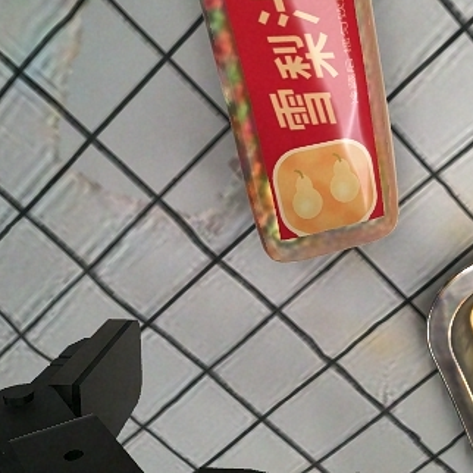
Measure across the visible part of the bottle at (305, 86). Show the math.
True span ≈ 5.6 cm
Opposite edges: (226, 107), (381, 68)
Span in the image = √((381 - 226)² + (107 - 68)²) = 160 px
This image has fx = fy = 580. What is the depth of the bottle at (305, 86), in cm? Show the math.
Depth = focal length · true span / span in the image = 580 · 5.6 / 160 = 20.3 cm
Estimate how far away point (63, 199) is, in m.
0.258
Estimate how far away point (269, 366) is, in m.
0.282
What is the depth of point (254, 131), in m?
0.206
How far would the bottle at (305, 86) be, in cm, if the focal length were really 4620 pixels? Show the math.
Depth = focal length · true span / span in the image = 4620 · 5.6 / 160 = 161.7 cm
